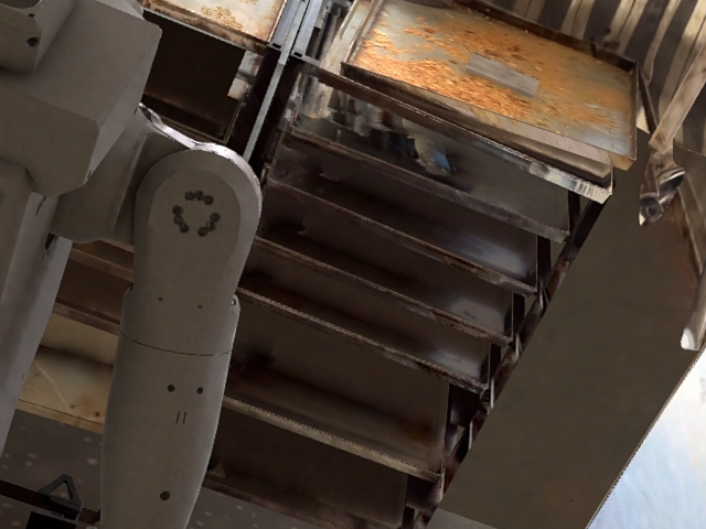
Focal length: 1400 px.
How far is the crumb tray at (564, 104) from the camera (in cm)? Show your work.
Real span ≈ 47.0 cm
Edges: (360, 23), (636, 114)
Apparent span = √((636 − 360)² + (114 − 23)²) = 291 px
Distance from the camera = focal length × real span / apparent span = 1400 × 47.0 / 291 = 226.1 cm
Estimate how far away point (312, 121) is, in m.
2.15
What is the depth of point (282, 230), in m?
2.27
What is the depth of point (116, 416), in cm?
140.1
